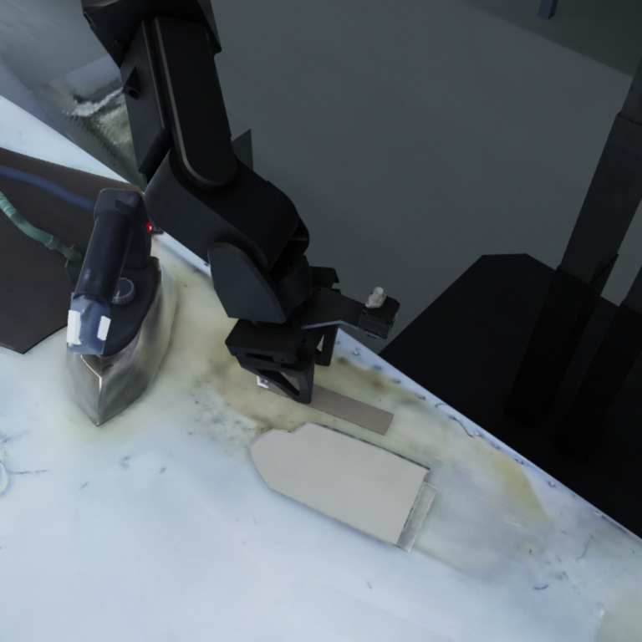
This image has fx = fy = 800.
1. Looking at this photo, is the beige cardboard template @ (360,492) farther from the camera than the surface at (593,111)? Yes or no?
No.
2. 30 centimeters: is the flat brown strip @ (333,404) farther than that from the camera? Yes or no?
Yes.
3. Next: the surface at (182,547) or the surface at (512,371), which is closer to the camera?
surface at (182,547)
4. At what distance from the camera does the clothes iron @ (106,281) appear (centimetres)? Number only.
68.2
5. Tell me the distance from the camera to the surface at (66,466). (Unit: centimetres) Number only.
70.2
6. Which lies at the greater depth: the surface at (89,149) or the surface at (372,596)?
surface at (89,149)
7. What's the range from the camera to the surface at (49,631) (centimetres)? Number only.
61.2
